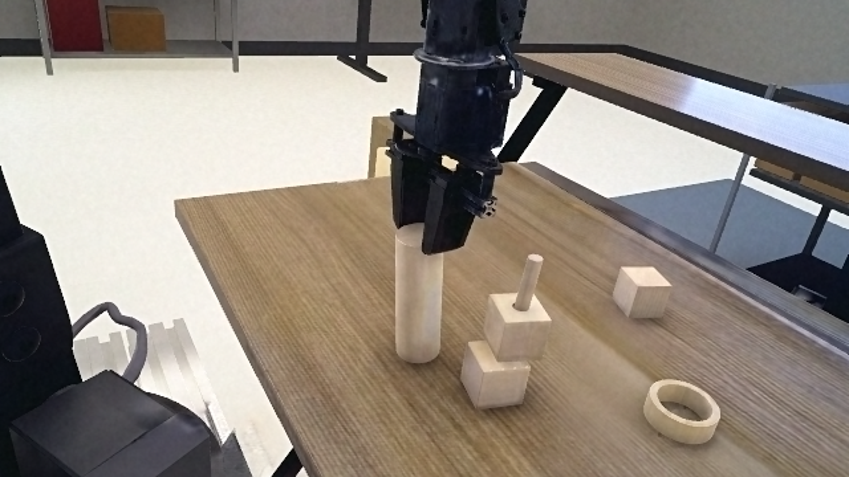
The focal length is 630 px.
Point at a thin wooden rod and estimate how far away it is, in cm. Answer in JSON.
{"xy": [531, 265], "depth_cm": 35.8}
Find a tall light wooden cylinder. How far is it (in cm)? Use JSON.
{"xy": [418, 274], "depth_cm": 37.4}
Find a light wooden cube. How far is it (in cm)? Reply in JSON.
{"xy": [506, 380], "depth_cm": 37.2}
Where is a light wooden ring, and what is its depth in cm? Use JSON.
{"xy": [653, 406], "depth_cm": 38.0}
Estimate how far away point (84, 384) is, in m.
0.168
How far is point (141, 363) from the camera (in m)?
0.241
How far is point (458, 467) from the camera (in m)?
0.337
